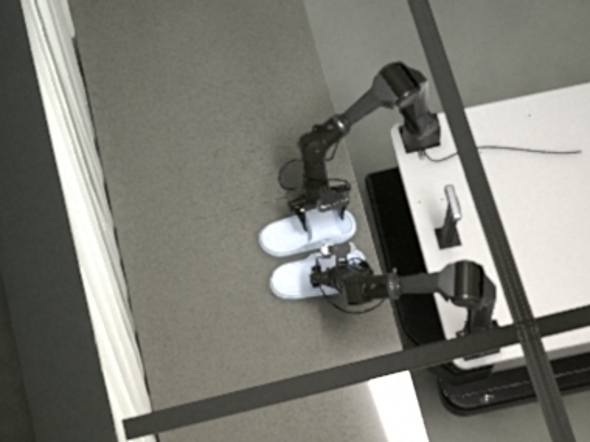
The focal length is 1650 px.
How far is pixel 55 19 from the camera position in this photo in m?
3.369

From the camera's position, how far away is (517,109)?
432.3cm

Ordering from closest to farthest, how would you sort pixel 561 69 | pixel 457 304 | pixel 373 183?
pixel 457 304 < pixel 373 183 < pixel 561 69

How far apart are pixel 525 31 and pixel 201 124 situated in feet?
4.866

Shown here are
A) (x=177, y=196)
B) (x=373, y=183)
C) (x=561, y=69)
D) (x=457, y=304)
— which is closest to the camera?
(x=457, y=304)

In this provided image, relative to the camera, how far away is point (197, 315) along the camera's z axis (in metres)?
4.005

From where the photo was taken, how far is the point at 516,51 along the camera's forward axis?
17.177 feet

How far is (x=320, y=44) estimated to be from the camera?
525.1 centimetres

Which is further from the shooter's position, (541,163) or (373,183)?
(373,183)

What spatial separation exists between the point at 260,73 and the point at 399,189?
0.719 metres

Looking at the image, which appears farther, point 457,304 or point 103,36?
point 103,36

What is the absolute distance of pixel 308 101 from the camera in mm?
4223

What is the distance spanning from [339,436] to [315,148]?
68.2 cm

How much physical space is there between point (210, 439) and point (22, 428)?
3.306 ft

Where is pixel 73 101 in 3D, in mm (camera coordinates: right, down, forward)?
(-467, -253, 3468)

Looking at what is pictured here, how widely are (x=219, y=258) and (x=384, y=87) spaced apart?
1.950 ft

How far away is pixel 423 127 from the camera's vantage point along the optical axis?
13.517 feet

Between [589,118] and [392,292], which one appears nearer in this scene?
[392,292]

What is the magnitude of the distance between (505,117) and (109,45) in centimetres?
104.9

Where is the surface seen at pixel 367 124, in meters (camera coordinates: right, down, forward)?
(0.225, -0.300, 5.142)

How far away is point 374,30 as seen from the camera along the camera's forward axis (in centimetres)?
526.8

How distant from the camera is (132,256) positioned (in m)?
4.064

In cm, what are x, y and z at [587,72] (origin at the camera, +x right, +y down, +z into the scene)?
(91.7, -46.8, 520.7)
